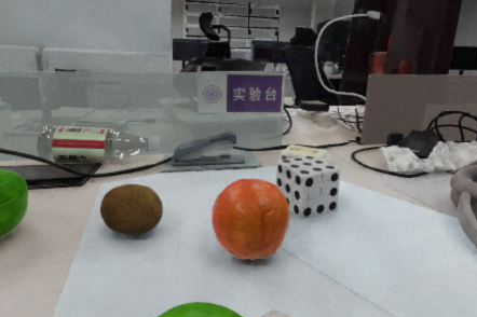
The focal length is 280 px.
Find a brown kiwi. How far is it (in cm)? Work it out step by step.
Position in the image: (124, 212)
Edge pixels: (100, 209), (162, 209)
Apparent span = 162 - 100 = 62 px
Real span ≈ 6.6 cm
Distance = focal length · real span / apparent span = 280 · 6.6 / 62 = 29.8 cm
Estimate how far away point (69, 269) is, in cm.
26.3
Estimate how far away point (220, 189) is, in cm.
43.0
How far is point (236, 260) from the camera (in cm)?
27.6
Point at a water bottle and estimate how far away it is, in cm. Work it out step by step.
Position in the image: (85, 151)
Edge pixels: (93, 162), (94, 127)
Apparent span = √((94 - 93)² + (162 - 127)²) = 35 px
Real span ≈ 6.4 cm
Distance = focal length · real span / apparent span = 280 · 6.4 / 35 = 51.2 cm
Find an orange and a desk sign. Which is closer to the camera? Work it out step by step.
Orange: at (253, 233), depth ≈ 24.3 cm
Desk sign: at (245, 98), depth ≈ 58.8 cm
Compare the depths: 24.3 < 58.8
Answer: orange
